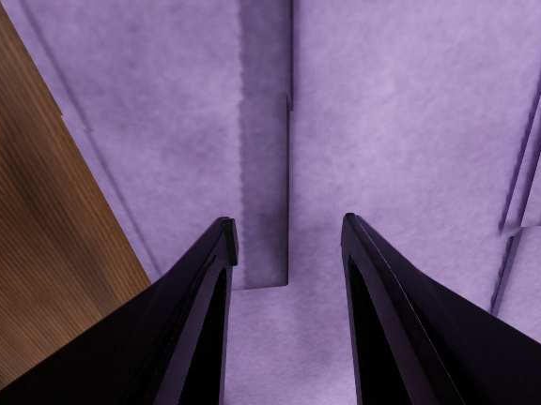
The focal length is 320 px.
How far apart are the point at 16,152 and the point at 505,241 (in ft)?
0.626

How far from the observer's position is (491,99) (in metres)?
0.104

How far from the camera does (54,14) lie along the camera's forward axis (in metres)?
0.083

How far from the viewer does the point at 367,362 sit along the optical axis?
7.4 cm

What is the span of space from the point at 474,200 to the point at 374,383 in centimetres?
8.7

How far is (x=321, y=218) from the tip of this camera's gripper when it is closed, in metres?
0.030

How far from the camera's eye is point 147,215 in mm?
114

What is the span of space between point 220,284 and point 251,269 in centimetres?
4.4

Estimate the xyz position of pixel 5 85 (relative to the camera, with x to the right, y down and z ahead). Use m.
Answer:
(-0.080, -0.035, 0.099)

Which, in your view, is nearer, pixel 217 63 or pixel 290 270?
pixel 217 63

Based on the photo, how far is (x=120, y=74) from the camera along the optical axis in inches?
3.56

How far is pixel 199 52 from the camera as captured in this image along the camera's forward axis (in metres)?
0.088

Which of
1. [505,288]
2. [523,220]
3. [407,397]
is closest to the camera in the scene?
[407,397]

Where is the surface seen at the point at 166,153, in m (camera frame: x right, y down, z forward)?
(-0.033, -0.016, 0.103)

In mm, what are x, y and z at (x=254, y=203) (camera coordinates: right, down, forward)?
(-6, 1, 113)

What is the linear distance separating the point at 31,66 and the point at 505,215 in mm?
175

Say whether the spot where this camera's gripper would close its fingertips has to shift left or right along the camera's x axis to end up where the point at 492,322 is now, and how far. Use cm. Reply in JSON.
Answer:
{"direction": "right", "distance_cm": 2.6}

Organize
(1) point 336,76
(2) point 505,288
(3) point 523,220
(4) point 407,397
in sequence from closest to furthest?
(4) point 407,397 → (1) point 336,76 → (3) point 523,220 → (2) point 505,288

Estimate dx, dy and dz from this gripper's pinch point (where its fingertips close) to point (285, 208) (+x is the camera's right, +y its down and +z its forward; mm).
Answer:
(0, -6, 17)

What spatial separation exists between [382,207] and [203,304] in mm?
85

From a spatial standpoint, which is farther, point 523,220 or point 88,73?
point 523,220

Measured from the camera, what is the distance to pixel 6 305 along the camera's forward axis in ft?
0.471

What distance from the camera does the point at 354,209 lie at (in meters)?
0.122

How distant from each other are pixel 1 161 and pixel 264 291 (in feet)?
0.352

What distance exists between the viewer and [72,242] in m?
0.129

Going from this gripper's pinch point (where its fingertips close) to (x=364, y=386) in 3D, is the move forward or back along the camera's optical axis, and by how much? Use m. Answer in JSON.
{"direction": "back", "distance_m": 0.026}
